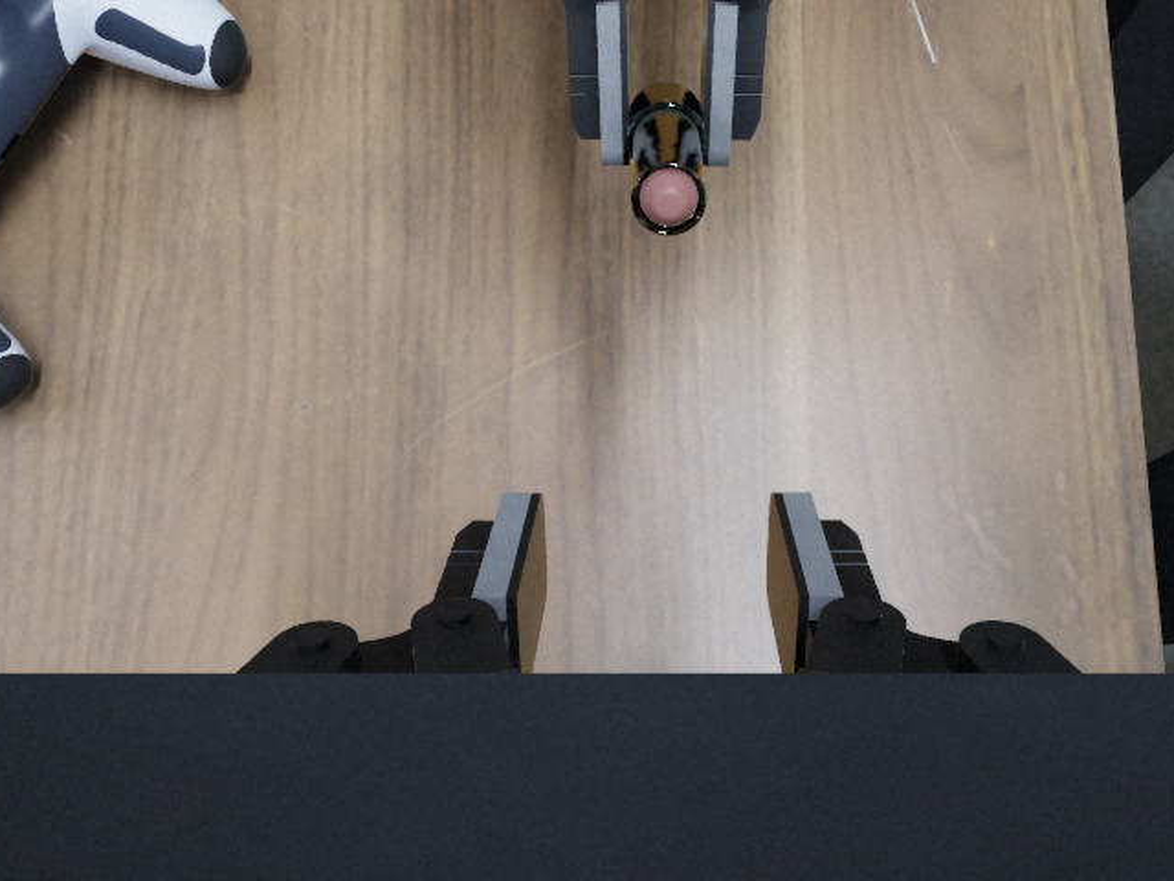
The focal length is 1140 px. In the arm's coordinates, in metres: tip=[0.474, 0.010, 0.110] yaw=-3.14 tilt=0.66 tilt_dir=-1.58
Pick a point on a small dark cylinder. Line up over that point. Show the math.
Small dark cylinder: pixel (668, 186)
Spot straight below the gripper: (652, 624)
Offset right in the image: about 0.003 m
Offset up in the image: about 0.073 m
Image right, in the arm's axes = (cos(yaw), sin(yaw)) = (cos(-3.14), sin(-3.14)) = (-1.000, -0.002)
Image up, in the arm's axes = (-sin(yaw), cos(yaw)) = (0.002, -1.000)
Move = offset right * image right + offset up * image up = 0.003 * (-1.000, -0.002) + 0.073 * (0.002, -1.000) = (-0.003, -0.073) m
New position = tip + move = (0.474, 0.010) + (-0.003, -0.073) = (0.471, -0.063) m
Length of the move = sqrt((-0.003)^2 + (-0.073)^2) = 0.073 m
Lined up before the move (within 0.02 m)? 0.073 >= 0.02, so no
